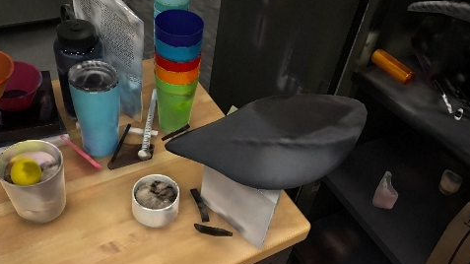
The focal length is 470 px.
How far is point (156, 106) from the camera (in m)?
1.060
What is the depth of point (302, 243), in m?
1.590
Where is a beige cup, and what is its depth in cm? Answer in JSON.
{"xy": [37, 201], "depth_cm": 75.9}
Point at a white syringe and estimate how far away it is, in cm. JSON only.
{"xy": [144, 153], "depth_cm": 92.5}
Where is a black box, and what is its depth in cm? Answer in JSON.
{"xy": [38, 121], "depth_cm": 91.7}
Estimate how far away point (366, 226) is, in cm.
122.0
